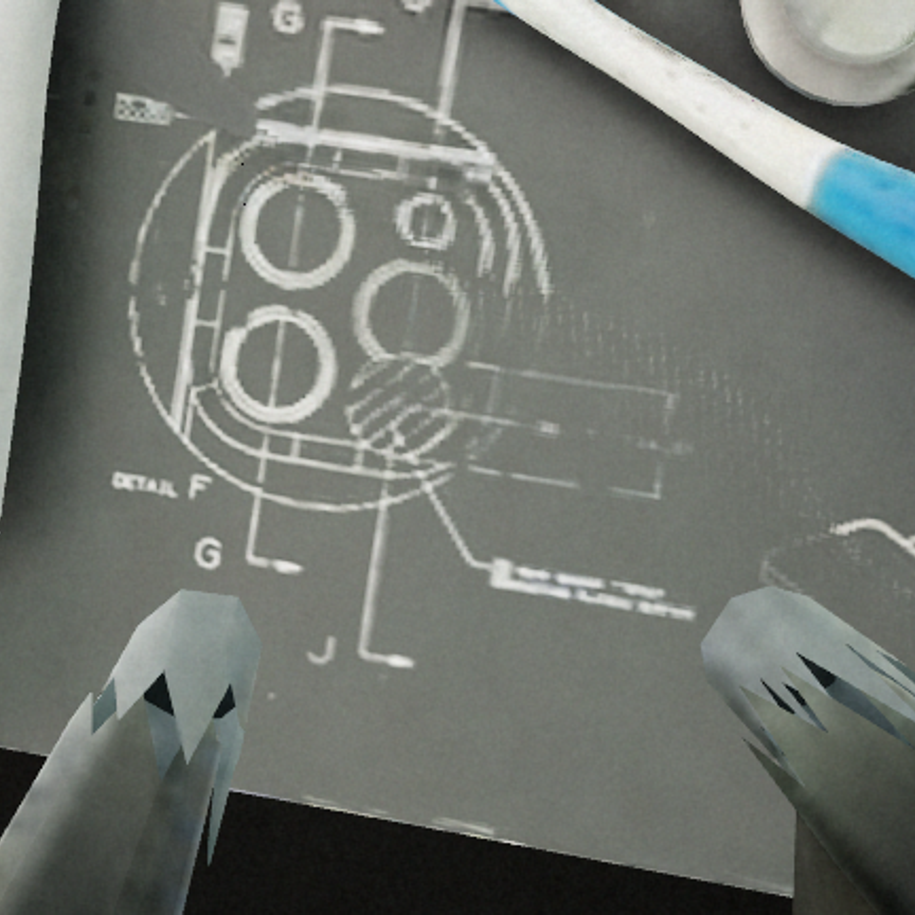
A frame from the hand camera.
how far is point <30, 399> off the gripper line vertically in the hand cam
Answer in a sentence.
In the gripper frame, the vertical correction needed to align with point <30, 399> is 0.019 m up.
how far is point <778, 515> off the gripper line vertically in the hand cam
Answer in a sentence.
In the gripper frame, the vertical correction needed to align with point <778, 515> is 0.006 m up.
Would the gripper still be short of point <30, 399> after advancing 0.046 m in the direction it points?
yes
